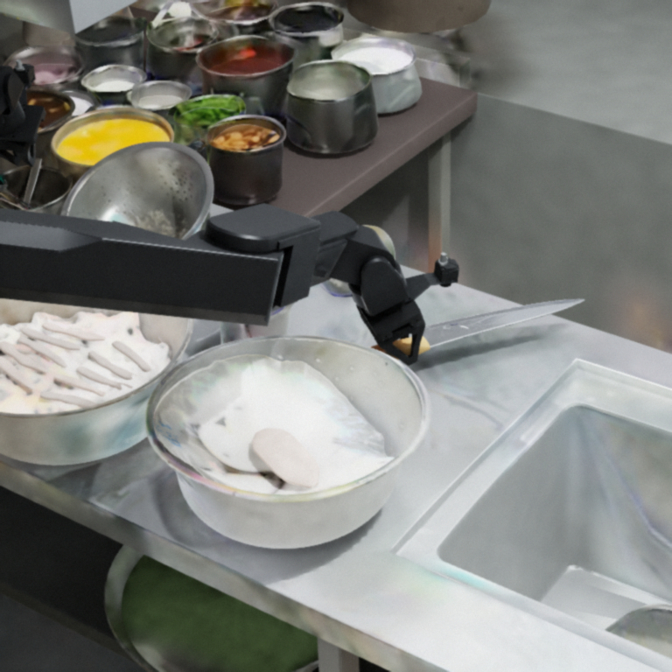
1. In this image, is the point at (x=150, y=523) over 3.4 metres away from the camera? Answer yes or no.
No.
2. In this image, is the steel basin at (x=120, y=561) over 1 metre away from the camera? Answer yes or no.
Yes.
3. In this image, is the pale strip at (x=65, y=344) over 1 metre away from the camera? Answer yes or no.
Yes.
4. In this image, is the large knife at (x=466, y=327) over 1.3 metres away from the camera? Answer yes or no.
Yes.
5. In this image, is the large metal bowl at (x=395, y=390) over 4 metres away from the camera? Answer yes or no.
No.
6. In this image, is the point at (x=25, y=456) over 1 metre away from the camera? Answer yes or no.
Yes.
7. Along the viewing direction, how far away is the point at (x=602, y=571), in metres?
It's roughly 2.28 metres from the lens.
